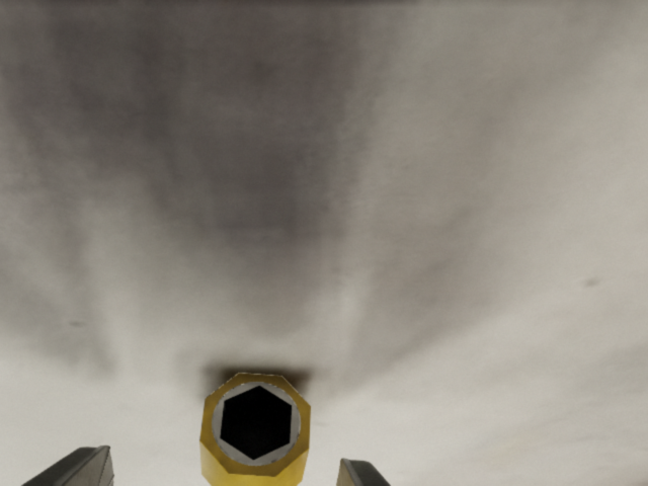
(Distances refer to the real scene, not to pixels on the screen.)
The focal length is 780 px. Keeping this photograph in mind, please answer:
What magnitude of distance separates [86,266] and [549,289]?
0.241 feet

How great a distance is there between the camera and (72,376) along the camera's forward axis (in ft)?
0.508

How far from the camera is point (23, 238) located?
0.386 feet

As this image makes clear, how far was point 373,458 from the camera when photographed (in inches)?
7.28

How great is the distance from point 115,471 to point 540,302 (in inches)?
4.79

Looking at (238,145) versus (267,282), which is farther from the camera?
(267,282)

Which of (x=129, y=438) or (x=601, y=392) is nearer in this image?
(x=601, y=392)

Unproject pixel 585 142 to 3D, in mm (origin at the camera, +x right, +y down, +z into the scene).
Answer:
(33, -13, 98)

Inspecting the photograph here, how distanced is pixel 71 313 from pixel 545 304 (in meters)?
0.080

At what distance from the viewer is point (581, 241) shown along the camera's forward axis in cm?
11.4

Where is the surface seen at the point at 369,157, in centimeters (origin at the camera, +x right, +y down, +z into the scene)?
(0.6, -1.1, 10.1)

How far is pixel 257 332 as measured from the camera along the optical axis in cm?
13.9

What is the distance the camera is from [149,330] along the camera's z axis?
13.9cm

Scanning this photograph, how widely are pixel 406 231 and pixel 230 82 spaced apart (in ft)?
0.119

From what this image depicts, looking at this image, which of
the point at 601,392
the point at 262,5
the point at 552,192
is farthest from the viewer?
the point at 601,392

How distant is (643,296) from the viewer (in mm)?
126

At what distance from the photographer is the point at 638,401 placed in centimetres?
15.6
